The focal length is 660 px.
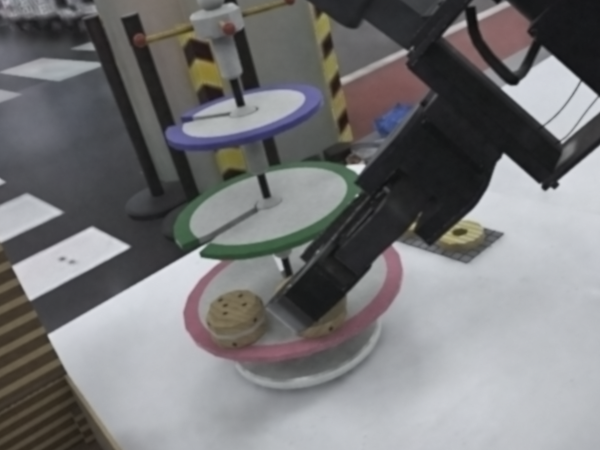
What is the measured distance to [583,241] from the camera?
721 mm

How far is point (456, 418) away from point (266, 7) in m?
0.374

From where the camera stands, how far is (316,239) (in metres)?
0.466

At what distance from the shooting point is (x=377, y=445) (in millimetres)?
540

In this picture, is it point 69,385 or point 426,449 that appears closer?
point 426,449

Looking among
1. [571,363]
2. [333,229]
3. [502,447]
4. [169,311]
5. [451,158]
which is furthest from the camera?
[169,311]

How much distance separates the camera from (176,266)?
898 millimetres

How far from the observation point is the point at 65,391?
0.601 m

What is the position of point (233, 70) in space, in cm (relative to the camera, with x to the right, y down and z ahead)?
(-5.6, -13.0, 55.4)

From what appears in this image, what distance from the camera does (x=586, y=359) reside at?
0.565 m

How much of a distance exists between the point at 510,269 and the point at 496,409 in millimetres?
207

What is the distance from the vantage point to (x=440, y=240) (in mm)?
767

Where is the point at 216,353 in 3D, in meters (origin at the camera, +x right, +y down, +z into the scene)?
(-0.073, 0.112, 0.588)

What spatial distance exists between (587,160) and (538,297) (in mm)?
417

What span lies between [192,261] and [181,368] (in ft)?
0.752

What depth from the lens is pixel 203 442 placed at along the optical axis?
59.2 cm

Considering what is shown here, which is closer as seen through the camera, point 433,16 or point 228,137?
point 433,16
